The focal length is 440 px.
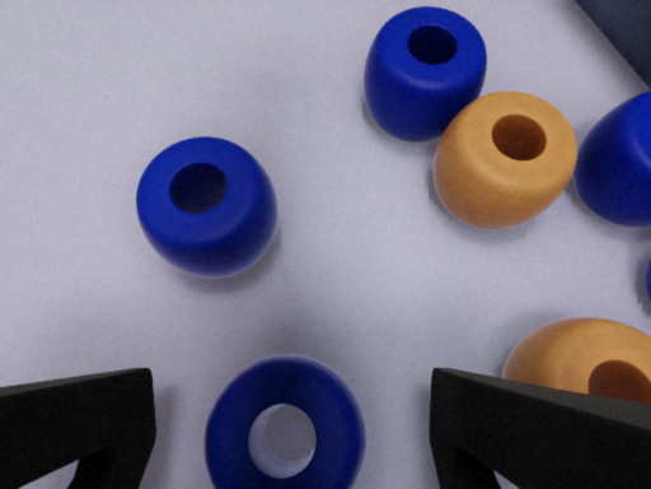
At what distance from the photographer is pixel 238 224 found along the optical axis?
0.270ft

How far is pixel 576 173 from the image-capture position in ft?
0.340

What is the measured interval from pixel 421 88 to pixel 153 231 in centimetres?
6.2

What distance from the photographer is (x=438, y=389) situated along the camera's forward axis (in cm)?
7.4

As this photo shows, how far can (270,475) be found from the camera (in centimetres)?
6.9

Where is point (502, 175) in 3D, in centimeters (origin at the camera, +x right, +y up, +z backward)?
(3.5, 1.4, -8.6)

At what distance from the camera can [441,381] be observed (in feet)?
0.235

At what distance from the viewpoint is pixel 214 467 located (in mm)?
68

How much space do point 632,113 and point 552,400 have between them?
0.078 m

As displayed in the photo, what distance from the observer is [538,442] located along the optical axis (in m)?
0.042

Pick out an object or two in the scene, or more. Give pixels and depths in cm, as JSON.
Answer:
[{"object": "orange bead", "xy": [490, 150], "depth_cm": 8.8}, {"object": "blue bead", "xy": [335, 453], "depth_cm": 6.9}]

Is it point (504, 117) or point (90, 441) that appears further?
point (504, 117)

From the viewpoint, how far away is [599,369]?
0.083 meters

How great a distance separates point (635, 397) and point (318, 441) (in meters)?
0.056

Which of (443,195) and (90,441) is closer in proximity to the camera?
(90,441)

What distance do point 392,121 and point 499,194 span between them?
31 millimetres

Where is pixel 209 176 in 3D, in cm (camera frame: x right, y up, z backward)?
(-2.4, 1.4, -9.2)

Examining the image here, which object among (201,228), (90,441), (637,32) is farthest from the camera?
(637,32)
